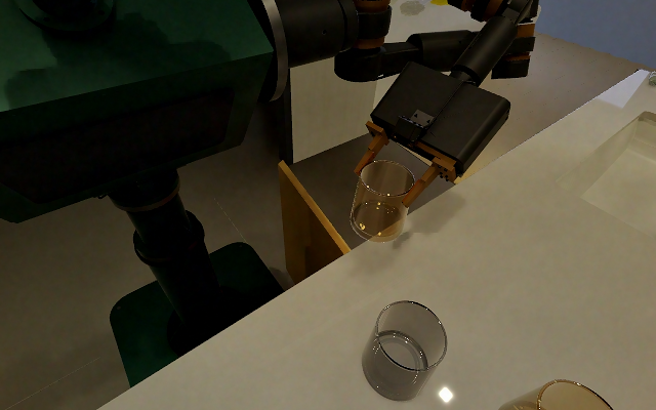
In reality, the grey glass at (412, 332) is 7.0 centimeters wide.
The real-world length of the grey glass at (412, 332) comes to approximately 10.8 centimeters.
